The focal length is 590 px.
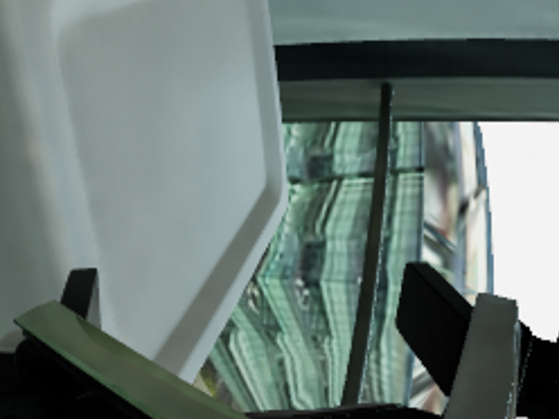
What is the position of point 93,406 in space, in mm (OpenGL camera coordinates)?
(-28, -31, -85)

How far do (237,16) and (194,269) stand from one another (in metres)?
0.21

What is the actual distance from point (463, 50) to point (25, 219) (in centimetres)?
165.6

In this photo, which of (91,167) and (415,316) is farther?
(91,167)

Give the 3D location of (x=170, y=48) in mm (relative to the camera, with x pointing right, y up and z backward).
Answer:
(-61, 94, -329)

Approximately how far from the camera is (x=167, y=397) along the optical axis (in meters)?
0.08

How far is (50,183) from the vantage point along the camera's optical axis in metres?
0.21

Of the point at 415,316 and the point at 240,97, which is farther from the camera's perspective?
the point at 240,97

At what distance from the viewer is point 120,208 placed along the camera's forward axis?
0.912ft

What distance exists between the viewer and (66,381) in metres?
0.10

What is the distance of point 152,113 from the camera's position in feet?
1.01

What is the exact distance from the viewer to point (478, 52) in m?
1.66

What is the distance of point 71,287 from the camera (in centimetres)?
13.5

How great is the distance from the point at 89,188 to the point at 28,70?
0.07m

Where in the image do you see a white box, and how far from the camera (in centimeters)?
(98, 104), 25.5 centimeters

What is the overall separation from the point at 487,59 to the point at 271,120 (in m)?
1.36

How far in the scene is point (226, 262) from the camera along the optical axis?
42.3cm
